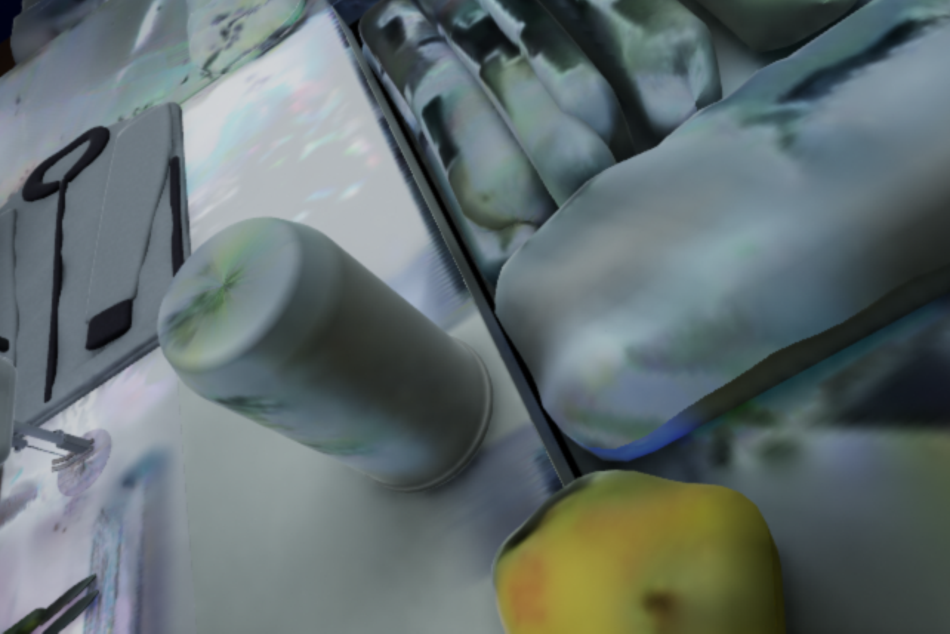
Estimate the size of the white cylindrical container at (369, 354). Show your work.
True size ≈ 17.3 cm
Edges: (177, 272), (488, 428)
Size in the image = √((488 − 177)² + (428 − 272)²) = 348 px
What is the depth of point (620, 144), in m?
0.430
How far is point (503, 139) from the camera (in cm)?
44.0
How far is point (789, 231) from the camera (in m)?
0.313
